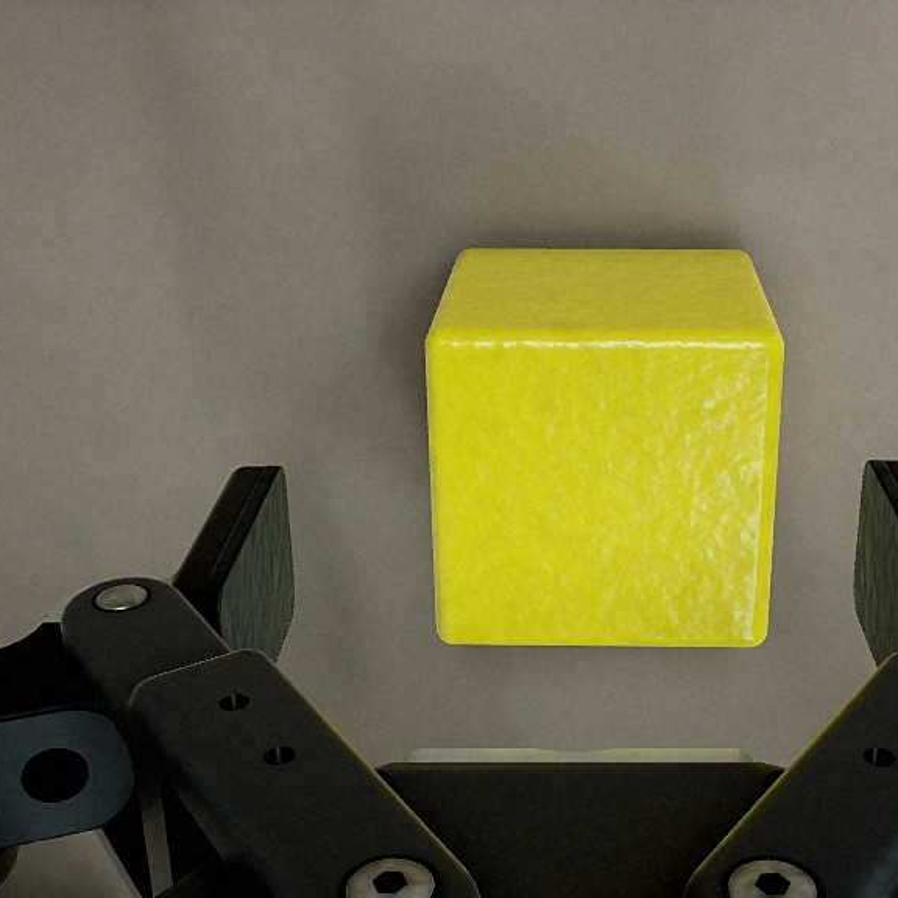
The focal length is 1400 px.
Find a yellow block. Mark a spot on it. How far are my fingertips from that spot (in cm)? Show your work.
Where the fingertips would meet: at (573, 500), depth ≈ 19.3 cm
Yellow block: at (635, 370), depth ≈ 19.0 cm
Forward = object depth - fingertip depth = 19.0 - 19.3 = -0.3 cm
Right of the fingertips ≈ 0.8 cm
Down from the fingertips ≈ -1.8 cm
Total distance = √(forward² + right² + down²) = √((-0.3)² + 0.8² + (-1.8)²) = 2.0 cm
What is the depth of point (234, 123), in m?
0.23
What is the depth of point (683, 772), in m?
0.12
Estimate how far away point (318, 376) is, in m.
0.24
